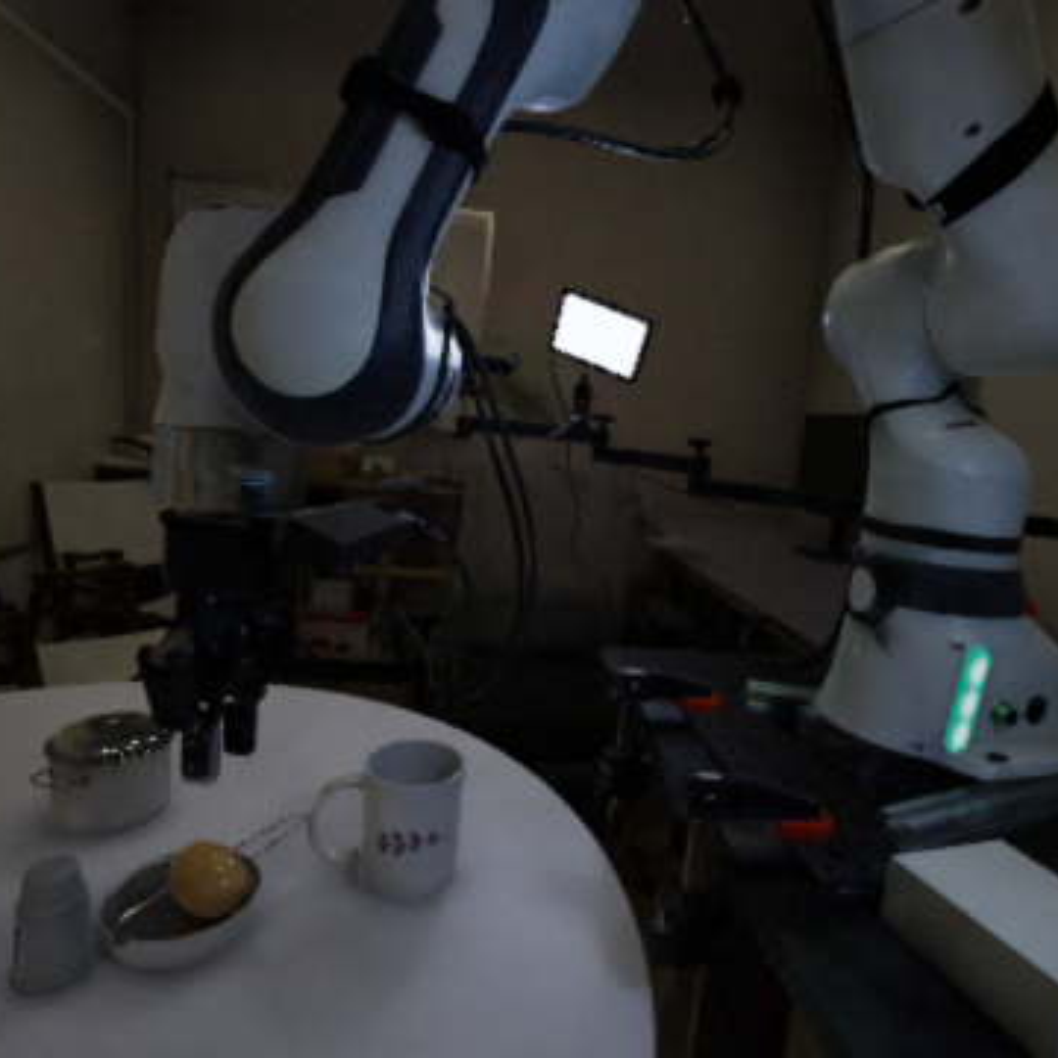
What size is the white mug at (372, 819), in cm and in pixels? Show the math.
Actual span ≈ 11.9 cm
Edge pixels: (309, 819), (461, 819)
Span in pixels = 461 - 309 = 152 px
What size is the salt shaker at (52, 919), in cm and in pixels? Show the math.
Actual span ≈ 7.9 cm
Edge pixels: (52, 858), (52, 990)
Span in pixels = 990 - 858 = 132 px
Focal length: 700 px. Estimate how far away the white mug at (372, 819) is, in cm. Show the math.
Depth = focal length * actual span / span in pixels = 700 * 11.9 / 152 = 54.8 cm
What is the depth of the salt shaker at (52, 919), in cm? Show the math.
Depth = focal length * actual span / span in pixels = 700 * 7.9 / 132 = 41.9 cm
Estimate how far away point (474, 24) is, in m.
0.323
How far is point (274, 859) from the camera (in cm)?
58.2
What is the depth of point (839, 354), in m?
0.600
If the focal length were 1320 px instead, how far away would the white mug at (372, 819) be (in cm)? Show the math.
Depth = focal length * actual span / span in pixels = 1320 * 11.9 / 152 = 103.3 cm
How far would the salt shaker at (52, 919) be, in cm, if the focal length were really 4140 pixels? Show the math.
Depth = focal length * actual span / span in pixels = 4140 * 7.9 / 132 = 247.8 cm
